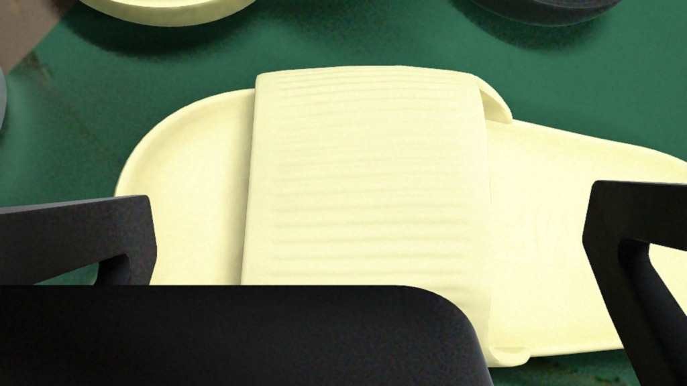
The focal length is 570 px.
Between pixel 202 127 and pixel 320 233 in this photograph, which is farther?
pixel 202 127

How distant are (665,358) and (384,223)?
0.278 feet

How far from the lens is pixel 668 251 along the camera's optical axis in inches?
9.57

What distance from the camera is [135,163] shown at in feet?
0.624

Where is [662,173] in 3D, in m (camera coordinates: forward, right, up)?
(0.250, 0.139, 0.008)

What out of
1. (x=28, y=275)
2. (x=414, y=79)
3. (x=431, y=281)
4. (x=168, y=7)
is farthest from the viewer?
(x=168, y=7)

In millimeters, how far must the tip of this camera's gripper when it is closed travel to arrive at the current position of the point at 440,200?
50

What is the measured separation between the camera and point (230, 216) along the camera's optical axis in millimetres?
208

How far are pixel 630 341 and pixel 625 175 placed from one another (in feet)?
0.545

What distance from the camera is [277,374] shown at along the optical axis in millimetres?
30

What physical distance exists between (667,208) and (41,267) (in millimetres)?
92

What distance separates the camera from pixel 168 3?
0.688ft

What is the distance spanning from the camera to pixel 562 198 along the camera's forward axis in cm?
23.6

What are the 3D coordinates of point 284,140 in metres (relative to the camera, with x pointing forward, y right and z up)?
(0.178, -0.018, 0.016)

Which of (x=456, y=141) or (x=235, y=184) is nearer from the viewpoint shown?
(x=456, y=141)

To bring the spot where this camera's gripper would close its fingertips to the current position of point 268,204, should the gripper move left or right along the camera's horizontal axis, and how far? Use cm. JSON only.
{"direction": "left", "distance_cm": 2.8}

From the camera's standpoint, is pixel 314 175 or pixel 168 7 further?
pixel 168 7

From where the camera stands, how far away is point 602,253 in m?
0.111

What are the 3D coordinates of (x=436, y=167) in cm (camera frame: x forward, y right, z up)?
(16.6, 2.7, 0.7)

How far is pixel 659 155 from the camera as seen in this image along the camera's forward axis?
9.70 inches

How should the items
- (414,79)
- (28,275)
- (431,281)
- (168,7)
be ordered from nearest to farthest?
(28,275) < (431,281) < (414,79) < (168,7)

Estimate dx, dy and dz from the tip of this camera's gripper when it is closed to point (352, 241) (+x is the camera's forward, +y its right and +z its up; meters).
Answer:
(0.046, -0.003, -0.009)

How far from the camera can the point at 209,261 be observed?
20.0 centimetres

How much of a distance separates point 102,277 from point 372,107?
10.0 cm

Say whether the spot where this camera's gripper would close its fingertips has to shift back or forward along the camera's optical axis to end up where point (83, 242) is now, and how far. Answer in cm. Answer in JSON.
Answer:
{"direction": "back", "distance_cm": 3.0}
